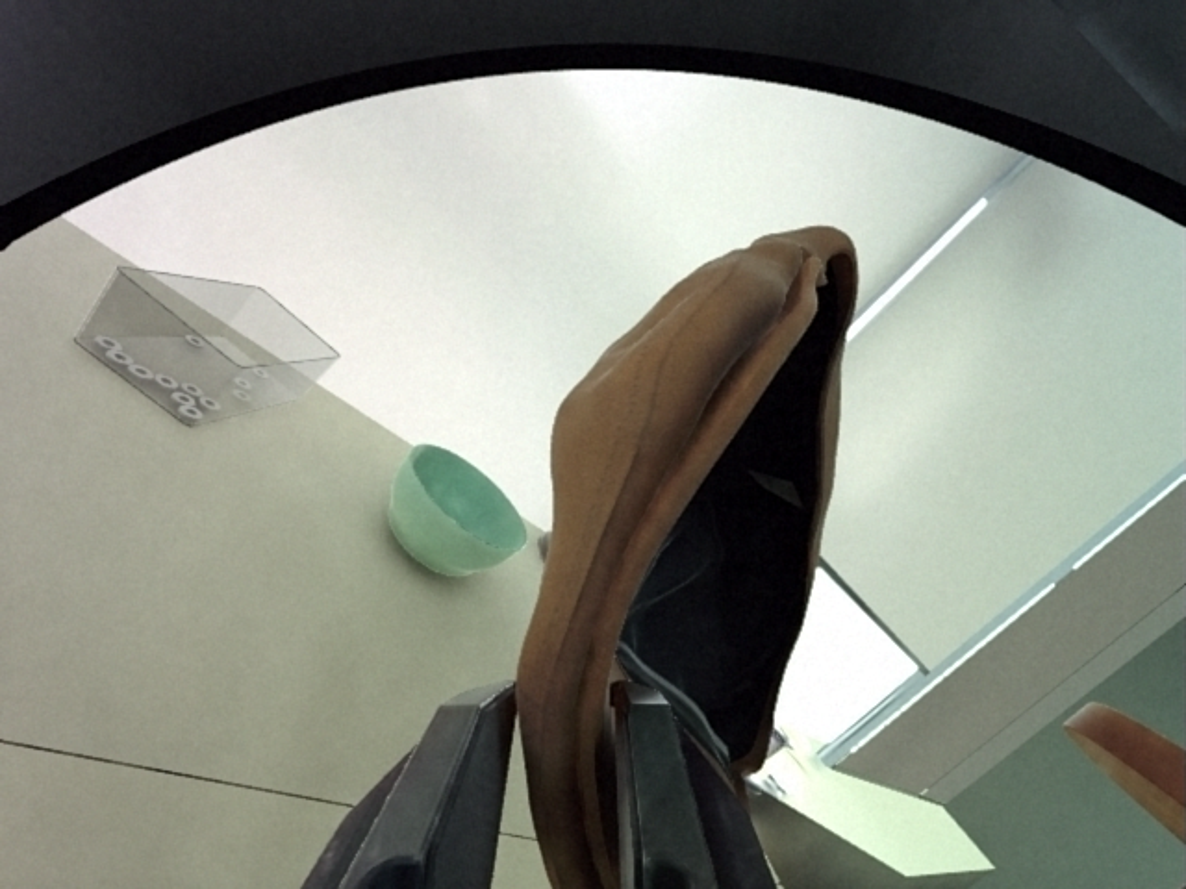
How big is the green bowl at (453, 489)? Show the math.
Real span ≈ 11.3 cm
Edge pixels: (400, 466), (498, 564)
Span in pixels = √((498 - 400)² + (564 - 466)²) = 139 px
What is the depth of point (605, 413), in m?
0.07
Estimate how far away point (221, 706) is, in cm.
20.7
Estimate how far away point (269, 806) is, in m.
0.19
